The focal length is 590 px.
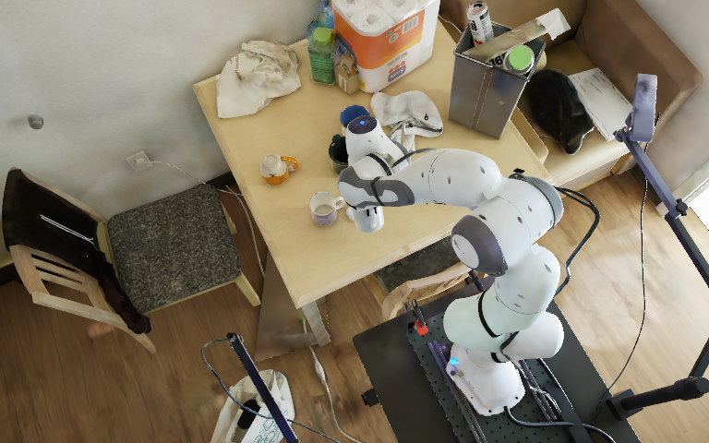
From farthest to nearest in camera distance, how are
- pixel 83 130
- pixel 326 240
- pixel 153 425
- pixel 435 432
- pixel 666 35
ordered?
pixel 153 425 > pixel 666 35 > pixel 83 130 > pixel 326 240 > pixel 435 432

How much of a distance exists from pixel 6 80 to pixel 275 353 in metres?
1.386

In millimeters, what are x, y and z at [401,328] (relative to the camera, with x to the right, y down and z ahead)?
(134, 306, 1684)

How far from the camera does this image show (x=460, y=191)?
105.4 cm

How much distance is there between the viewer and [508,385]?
4.876ft

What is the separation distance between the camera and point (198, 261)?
2.133 metres

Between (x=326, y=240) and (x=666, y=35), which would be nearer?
(x=326, y=240)

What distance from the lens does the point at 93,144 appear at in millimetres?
2104

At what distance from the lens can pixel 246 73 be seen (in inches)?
76.79

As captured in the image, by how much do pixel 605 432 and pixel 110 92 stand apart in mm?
1809

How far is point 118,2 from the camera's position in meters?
1.653

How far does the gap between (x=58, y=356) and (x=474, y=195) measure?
2.125 metres

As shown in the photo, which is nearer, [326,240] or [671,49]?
[326,240]

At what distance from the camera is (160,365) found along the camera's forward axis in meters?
2.437

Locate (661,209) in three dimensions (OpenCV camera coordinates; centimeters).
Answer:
(136.8, -5.6, 261.1)

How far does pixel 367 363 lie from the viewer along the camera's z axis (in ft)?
5.408

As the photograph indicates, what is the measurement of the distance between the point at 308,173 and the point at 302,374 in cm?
94.0
